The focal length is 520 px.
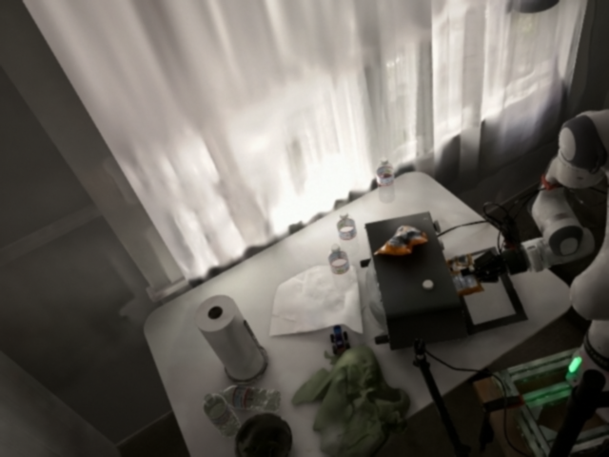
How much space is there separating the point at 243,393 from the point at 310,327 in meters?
0.291

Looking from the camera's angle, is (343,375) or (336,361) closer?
(343,375)

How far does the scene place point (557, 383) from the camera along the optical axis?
1.375 m

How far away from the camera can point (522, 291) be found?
1.585 metres

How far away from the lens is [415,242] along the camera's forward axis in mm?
1477

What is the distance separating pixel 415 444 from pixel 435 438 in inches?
3.26

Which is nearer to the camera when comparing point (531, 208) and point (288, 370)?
point (531, 208)

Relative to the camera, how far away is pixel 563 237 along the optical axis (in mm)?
1345

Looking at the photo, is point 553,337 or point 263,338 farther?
point 553,337

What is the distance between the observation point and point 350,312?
5.310 ft

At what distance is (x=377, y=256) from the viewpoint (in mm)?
1523

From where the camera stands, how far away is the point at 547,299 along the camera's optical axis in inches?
61.07

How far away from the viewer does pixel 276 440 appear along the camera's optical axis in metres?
1.417

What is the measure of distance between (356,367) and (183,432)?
0.531 m

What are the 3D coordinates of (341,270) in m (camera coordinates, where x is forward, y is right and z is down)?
(1.628, 0.115, 0.133)

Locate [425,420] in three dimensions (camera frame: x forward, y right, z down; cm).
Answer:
(211.8, 49.6, 78.4)

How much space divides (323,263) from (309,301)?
0.170m
